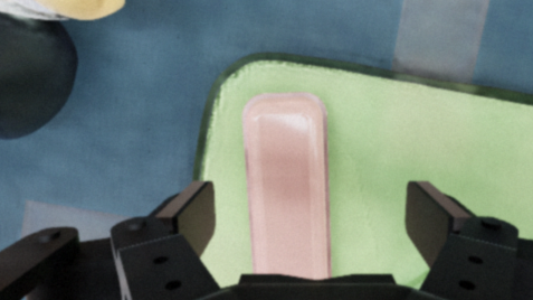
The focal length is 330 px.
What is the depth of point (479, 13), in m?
0.206
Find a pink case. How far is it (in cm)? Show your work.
Location: (289, 211)
Endpoints: (247, 187), (329, 184)
Span in the image = sqrt((329 - 247)^2 + (187 - 184)^2) = 82 px
Real span ≈ 5.2 cm
Distance from the camera = focal length * real span / span in the image = 330 * 5.2 / 82 = 20.9 cm
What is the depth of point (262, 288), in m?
0.062
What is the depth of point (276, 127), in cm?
18.7
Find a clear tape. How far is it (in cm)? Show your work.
Location: (426, 27)
Endpoints: (402, 10), (483, 25)
Span in the image = sqrt((483 - 402)^2 + (25 - 10)^2) = 82 px
Real span ≈ 5.2 cm
Distance from the camera = focal length * real span / span in the image = 330 * 5.2 / 82 = 20.9 cm
